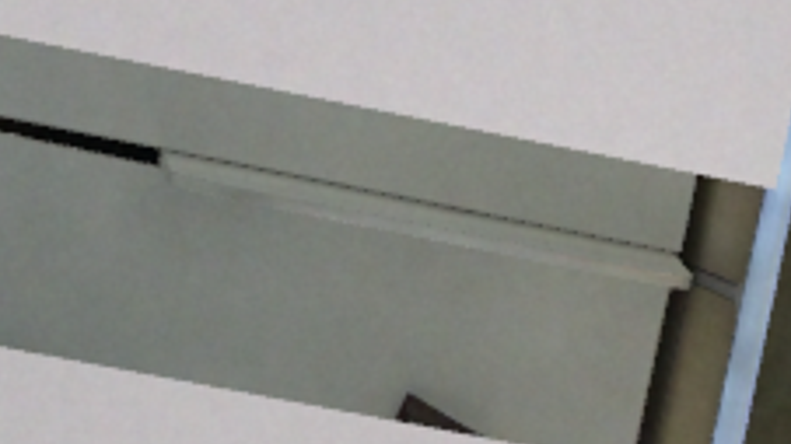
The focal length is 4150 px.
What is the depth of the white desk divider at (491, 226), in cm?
430.0
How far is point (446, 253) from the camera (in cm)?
438.9
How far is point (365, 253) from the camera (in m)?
4.378
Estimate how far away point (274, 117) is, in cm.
435.3
